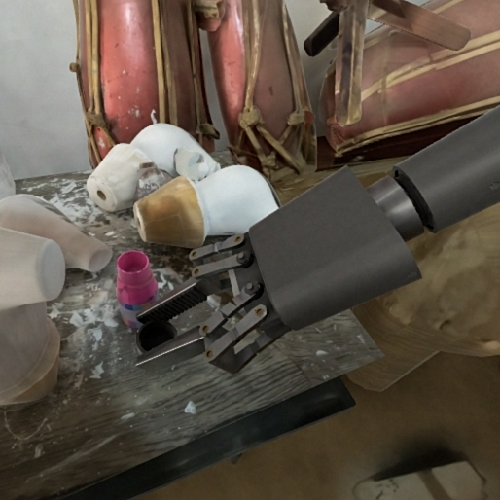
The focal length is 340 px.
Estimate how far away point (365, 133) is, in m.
0.804
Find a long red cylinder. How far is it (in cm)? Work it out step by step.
Location: (249, 37)
Edges: (212, 74), (299, 54)
Span in the image = √((299 - 212)² + (74 - 54)²) = 89 px
Real span ≈ 16.7 cm
Depth = focal length × real span / span in the image = 340 × 16.7 / 89 = 63.8 cm
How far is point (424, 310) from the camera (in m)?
0.606
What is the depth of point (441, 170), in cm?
18.2
